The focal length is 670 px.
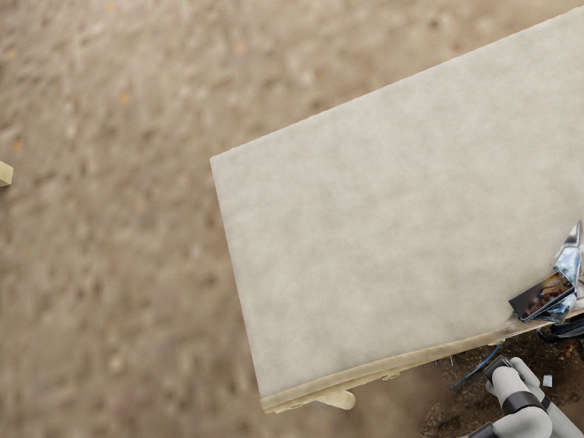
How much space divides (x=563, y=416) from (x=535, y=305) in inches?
11.26

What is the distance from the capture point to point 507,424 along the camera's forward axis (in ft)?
4.83

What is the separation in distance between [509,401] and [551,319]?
13.36 inches

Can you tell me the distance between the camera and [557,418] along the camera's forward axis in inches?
67.52

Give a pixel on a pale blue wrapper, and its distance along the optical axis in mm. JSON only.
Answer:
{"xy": [570, 265], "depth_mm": 1790}

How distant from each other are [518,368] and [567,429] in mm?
200

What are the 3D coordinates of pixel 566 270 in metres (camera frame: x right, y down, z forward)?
(0.731, 0.137, 1.787)

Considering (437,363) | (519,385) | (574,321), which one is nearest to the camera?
(519,385)

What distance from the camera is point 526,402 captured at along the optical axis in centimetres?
148.6

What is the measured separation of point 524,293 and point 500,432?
451 millimetres

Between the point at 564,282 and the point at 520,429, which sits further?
the point at 564,282

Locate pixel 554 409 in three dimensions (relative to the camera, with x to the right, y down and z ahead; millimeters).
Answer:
(672, 489, 1722)

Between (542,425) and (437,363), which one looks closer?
(542,425)

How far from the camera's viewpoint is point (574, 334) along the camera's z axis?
1.98 metres

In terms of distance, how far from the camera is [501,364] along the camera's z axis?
1.71m

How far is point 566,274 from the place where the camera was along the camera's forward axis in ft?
5.85

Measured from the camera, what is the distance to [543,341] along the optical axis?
7.387ft

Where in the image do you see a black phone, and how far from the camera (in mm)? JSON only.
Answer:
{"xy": [532, 303], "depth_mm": 1779}

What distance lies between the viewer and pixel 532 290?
1.79m
